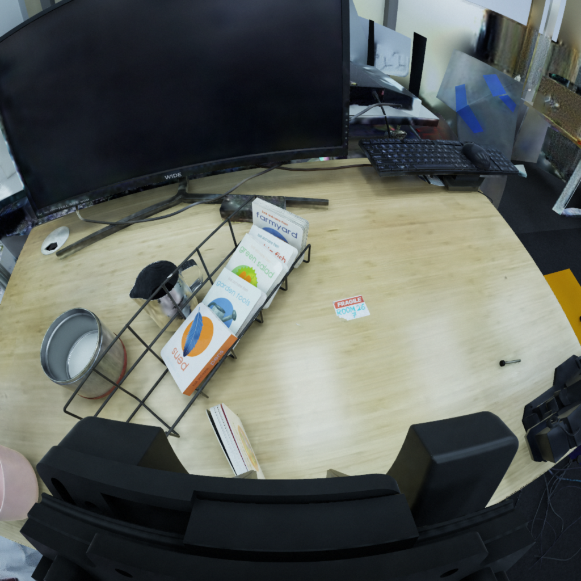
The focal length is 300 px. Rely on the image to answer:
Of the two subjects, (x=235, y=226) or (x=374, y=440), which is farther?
(x=235, y=226)

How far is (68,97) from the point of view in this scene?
1.196ft

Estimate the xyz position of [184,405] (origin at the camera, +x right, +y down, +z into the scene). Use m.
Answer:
(-0.142, 0.155, 0.364)

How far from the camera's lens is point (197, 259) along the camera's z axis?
50.6 cm

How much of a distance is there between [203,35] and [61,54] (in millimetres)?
274

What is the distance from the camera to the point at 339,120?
0.512 m

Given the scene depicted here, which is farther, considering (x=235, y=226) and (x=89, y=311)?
(x=235, y=226)

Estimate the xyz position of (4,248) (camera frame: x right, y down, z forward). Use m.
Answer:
(-1.097, -0.160, 0.762)

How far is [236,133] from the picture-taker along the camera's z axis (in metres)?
0.501

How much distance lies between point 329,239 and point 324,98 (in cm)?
27.4

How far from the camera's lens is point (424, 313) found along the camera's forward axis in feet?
1.422

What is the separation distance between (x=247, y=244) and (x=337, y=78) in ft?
1.178

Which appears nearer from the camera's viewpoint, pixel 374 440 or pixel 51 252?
pixel 374 440

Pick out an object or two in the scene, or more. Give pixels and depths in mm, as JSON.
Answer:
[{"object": "black wire rack", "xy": [198, 392], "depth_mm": 323}, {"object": "black keyboard", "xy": [413, 155], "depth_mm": 568}, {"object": "white book", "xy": [235, 440], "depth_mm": 252}]

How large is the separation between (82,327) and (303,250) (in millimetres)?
366

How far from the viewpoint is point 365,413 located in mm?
354

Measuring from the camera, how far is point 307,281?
0.473 m

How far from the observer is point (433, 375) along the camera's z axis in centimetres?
37.7
